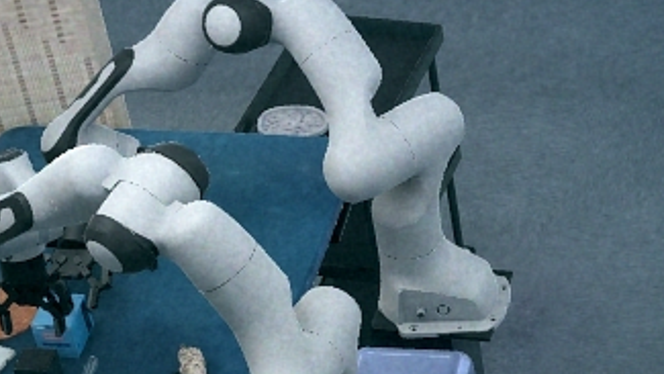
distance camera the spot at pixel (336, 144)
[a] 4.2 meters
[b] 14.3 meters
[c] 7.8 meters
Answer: [a] 4.2 meters
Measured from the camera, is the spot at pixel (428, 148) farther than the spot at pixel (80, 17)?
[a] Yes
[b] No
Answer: [b] No
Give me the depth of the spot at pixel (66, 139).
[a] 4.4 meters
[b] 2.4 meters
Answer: [a] 4.4 meters
